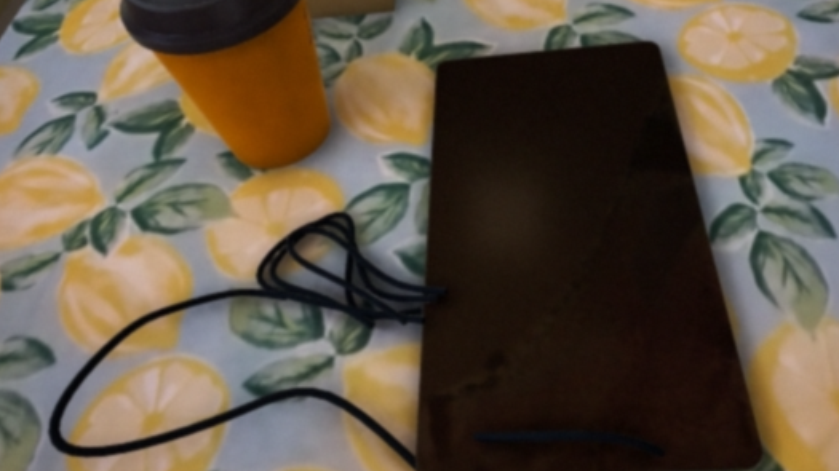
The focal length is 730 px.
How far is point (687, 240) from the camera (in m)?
0.37
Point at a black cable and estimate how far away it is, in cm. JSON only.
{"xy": [55, 427], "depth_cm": 29.4}
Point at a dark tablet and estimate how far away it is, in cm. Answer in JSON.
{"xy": [598, 329], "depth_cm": 34.4}
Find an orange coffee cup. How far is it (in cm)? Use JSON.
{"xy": [262, 53], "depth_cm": 36.8}
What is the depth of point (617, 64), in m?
0.46
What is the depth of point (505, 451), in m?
0.31
